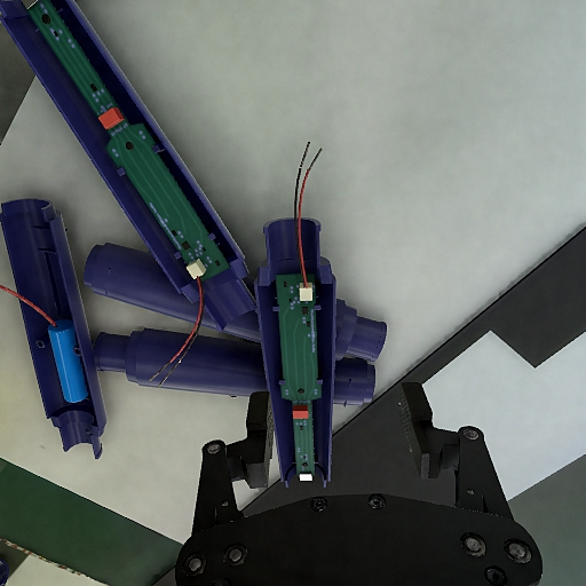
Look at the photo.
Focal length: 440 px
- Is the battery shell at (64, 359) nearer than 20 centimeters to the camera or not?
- nope
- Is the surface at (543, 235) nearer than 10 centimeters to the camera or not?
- nope
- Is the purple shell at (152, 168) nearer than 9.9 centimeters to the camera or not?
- nope
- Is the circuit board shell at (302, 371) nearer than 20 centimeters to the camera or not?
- nope
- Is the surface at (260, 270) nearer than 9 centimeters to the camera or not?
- nope
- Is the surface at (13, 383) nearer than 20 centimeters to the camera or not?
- nope
